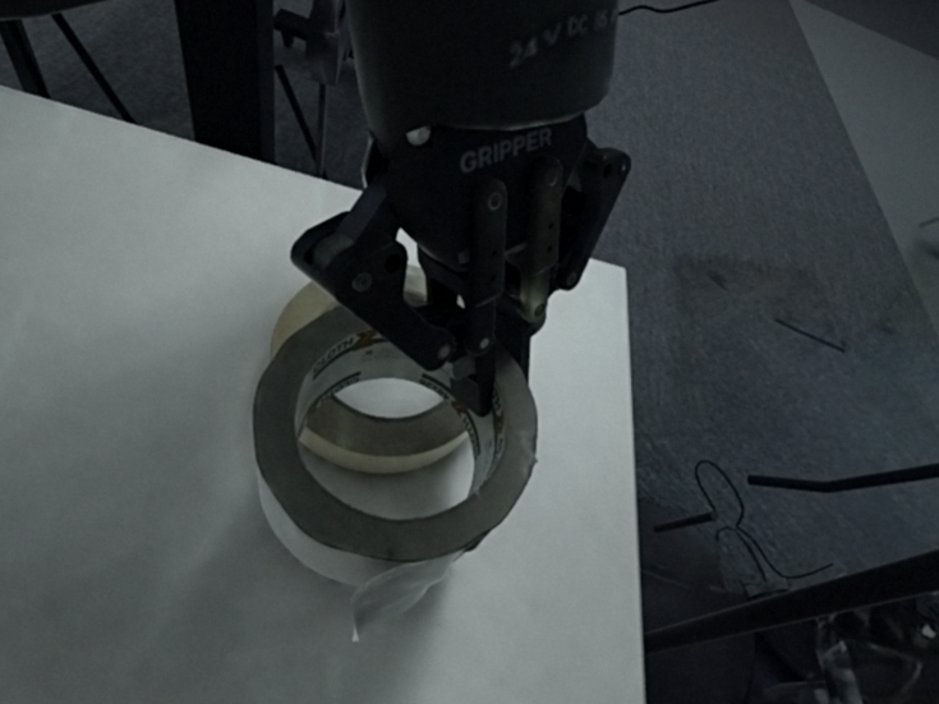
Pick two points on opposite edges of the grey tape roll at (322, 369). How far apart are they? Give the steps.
Actual size ≈ 10.5 cm
Edge pixels: (272, 528), (510, 355)
Size in pixels = √((510 - 272)² + (528 - 355)²) = 294 px
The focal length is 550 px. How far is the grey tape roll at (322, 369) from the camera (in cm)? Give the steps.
Depth = focal length × actual size / size in pixels = 550 × 10.5 / 294 = 19.6 cm
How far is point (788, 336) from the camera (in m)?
1.573
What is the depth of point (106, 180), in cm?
31.8
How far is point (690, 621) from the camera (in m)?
0.734
